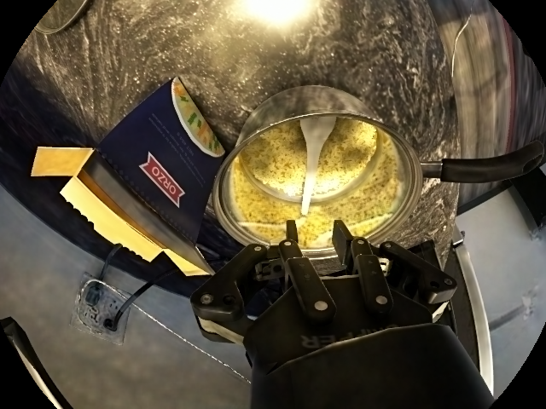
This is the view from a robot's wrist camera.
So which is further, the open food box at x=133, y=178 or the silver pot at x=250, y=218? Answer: The silver pot.
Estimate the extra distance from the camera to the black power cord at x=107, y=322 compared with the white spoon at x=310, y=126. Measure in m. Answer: About 0.05 metres.
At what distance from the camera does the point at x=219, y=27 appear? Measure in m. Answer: About 0.13 metres.
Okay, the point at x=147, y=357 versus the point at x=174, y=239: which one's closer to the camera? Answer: The point at x=174, y=239.
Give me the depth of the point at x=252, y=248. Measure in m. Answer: About 0.12 metres.
